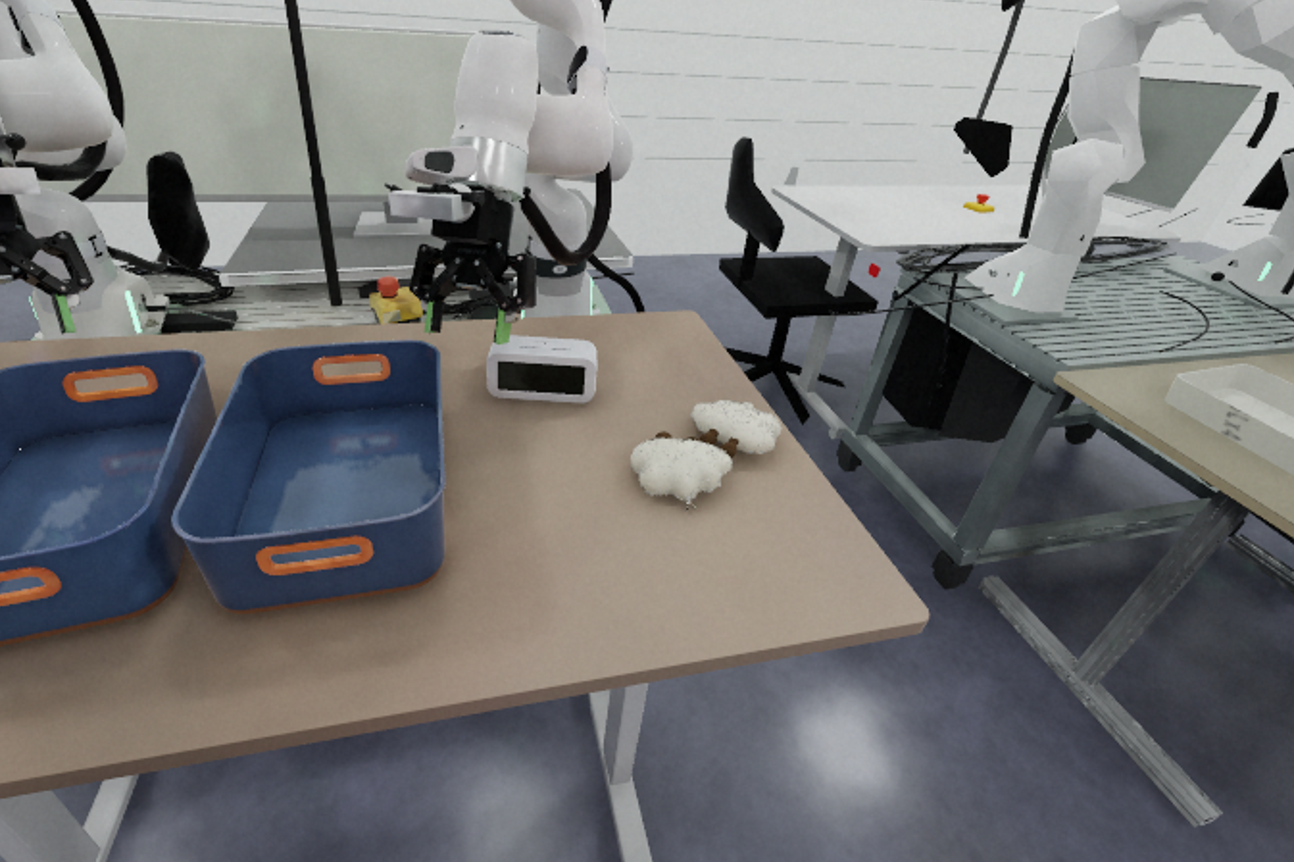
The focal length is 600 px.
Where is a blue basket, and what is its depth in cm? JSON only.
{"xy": [29, 541], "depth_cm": 52.0}
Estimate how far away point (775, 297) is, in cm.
208.8
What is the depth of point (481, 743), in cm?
123.4
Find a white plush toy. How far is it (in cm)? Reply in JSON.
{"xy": [695, 464], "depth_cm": 62.0}
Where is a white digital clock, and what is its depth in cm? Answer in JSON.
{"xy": [506, 376], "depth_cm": 74.7}
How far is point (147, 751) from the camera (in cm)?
39.8
